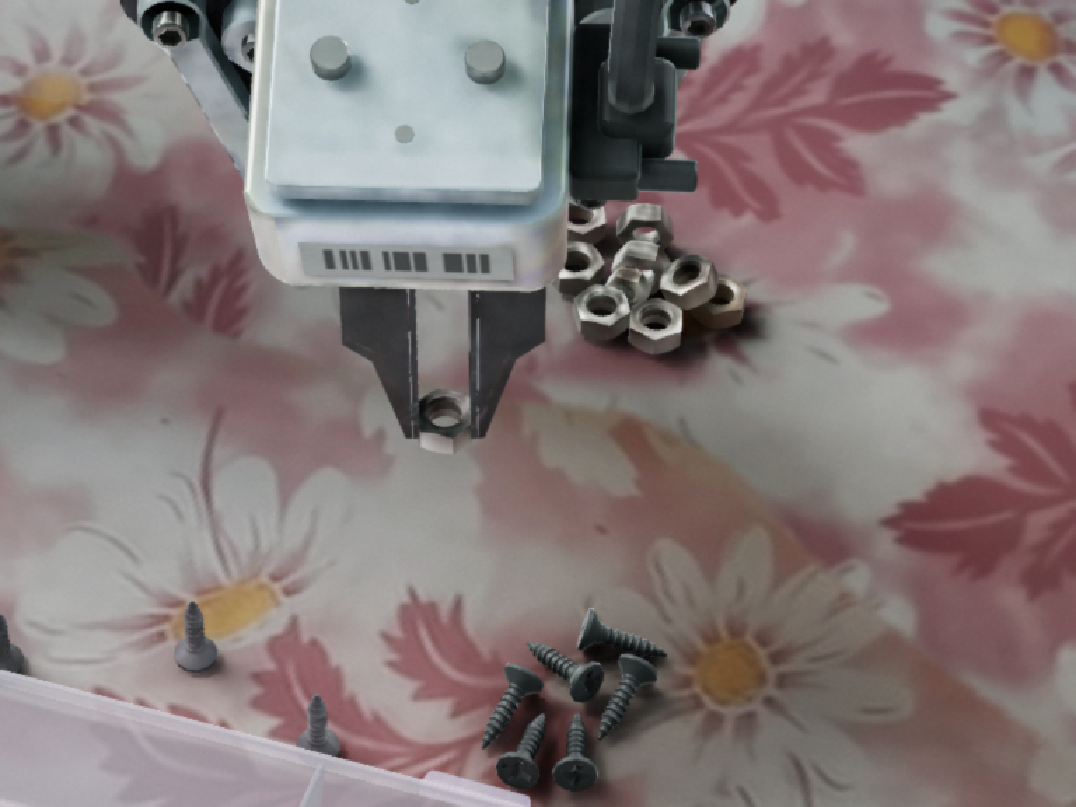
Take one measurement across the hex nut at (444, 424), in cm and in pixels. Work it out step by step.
Actual size ≈ 1.2 cm
Endpoints: (444, 389), (444, 453)
Apparent size = 453 − 389 = 64 px
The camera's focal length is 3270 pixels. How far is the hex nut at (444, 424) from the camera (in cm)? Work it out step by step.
Distance = focal length × actual size / apparent size = 3270 × 1.2 / 64 = 61.3 cm
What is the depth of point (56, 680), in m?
0.60
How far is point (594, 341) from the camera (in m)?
0.66
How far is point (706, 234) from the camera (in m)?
0.68
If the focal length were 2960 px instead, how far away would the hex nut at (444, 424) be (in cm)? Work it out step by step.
Distance = focal length × actual size / apparent size = 2960 × 1.2 / 64 = 55.5 cm
